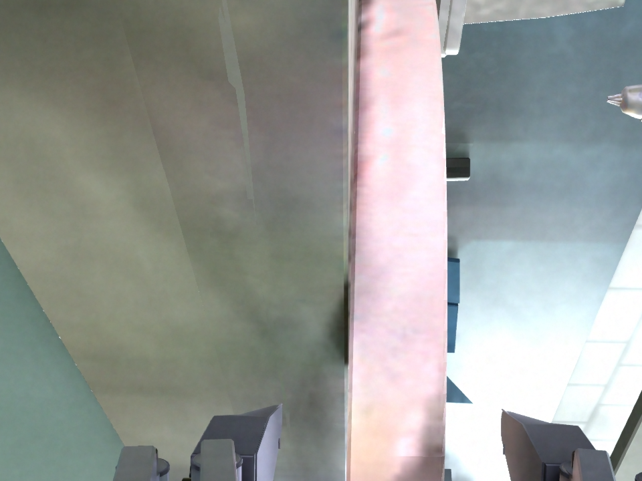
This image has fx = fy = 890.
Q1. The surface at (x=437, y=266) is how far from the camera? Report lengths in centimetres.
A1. Around 19.9cm.

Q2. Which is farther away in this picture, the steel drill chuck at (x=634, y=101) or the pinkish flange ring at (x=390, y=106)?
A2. The steel drill chuck.

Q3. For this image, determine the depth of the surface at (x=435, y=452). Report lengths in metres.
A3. Around 0.196m.

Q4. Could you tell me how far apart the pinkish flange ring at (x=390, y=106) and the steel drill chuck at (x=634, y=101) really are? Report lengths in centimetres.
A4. Around 99.6cm.

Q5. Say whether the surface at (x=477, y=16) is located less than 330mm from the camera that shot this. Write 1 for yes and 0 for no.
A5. 0

